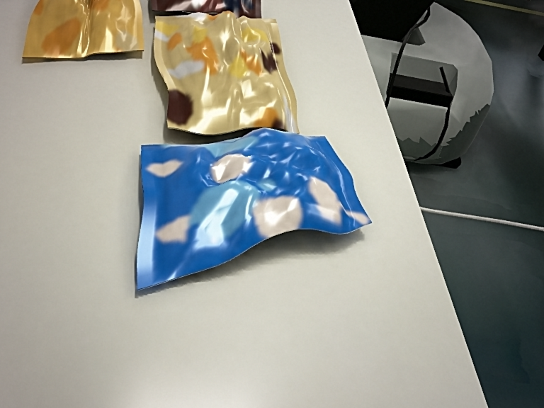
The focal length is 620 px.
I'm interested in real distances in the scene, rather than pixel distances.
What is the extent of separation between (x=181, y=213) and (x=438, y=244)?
4.255ft

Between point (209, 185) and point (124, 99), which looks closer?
point (209, 185)

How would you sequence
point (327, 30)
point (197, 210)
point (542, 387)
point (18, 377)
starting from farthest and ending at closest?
point (542, 387), point (327, 30), point (197, 210), point (18, 377)

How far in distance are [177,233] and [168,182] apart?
1.06 inches

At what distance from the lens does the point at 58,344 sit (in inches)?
7.18

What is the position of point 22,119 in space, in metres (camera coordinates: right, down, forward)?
(-0.102, -0.035, 0.255)

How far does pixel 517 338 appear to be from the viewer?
127.8 centimetres

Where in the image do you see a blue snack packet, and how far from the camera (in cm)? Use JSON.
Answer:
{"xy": [230, 198], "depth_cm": 22.3}

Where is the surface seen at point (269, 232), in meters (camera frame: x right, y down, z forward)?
(-0.001, 0.010, 0.220)

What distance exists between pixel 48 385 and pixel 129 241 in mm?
60

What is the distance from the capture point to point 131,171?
24.6 centimetres

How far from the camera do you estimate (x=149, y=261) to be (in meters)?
0.208

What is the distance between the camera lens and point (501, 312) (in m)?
1.323

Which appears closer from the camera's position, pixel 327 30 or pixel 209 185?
pixel 209 185

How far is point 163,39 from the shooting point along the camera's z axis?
1.042 ft

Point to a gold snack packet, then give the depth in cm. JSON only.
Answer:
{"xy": [192, 54], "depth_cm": 29.5}

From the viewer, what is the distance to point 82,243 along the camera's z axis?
213 mm

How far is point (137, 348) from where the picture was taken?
0.614 ft

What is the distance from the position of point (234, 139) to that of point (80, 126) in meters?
0.064
